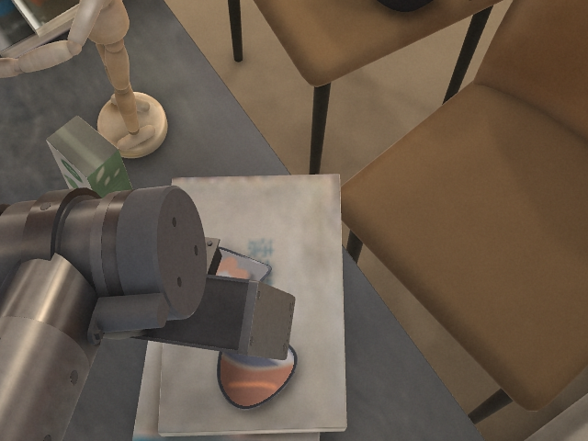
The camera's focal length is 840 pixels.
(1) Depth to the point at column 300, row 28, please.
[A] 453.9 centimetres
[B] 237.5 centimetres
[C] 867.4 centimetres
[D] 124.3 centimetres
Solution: [D]
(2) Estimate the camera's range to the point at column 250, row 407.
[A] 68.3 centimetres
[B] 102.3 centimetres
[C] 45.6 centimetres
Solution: [A]
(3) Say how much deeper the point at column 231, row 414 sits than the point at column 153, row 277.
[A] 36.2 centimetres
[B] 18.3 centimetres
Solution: [A]
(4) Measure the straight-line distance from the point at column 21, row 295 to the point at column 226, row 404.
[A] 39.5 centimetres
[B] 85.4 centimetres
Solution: [A]
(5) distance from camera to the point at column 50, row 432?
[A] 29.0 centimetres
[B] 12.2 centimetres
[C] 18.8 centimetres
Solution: [A]
